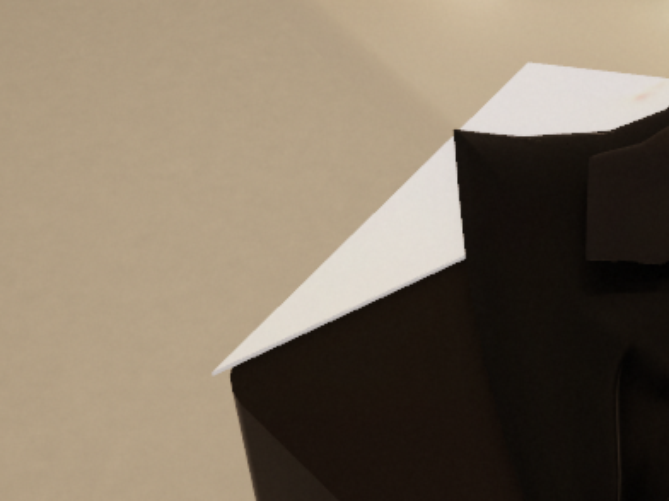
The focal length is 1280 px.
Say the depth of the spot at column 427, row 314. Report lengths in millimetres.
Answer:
Roughly 802 mm from the viewpoint.
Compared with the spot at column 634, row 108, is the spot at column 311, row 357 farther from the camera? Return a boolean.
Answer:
False
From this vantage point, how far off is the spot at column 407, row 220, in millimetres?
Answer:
Looks like 863 mm.
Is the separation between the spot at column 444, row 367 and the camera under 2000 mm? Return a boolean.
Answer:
True
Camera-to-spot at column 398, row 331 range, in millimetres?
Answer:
I'd say 793 mm.
